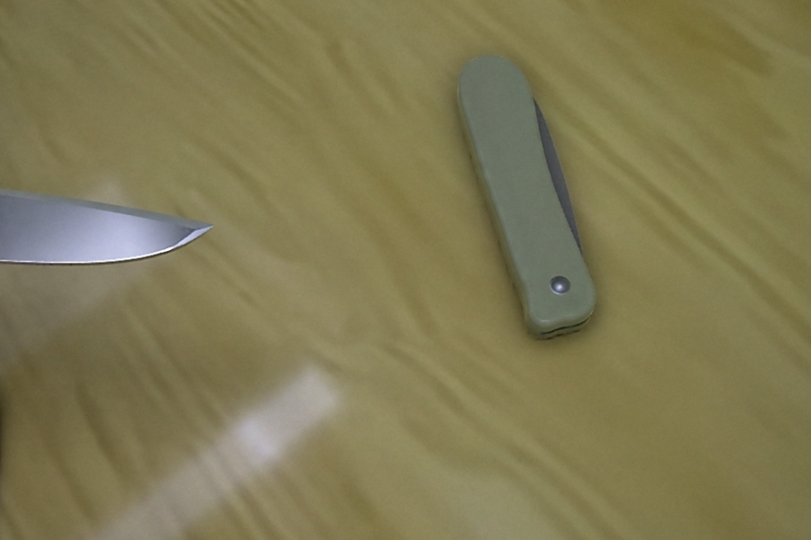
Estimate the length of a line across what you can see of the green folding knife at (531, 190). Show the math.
Actual size: about 2.6 cm
Endpoints: (487, 205), (565, 180)
Apparent size = sqrt((565 - 487)^2 + (205 - 180)^2) = 82 px
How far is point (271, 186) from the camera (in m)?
0.308
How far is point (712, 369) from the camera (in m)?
0.267
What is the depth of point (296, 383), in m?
0.271
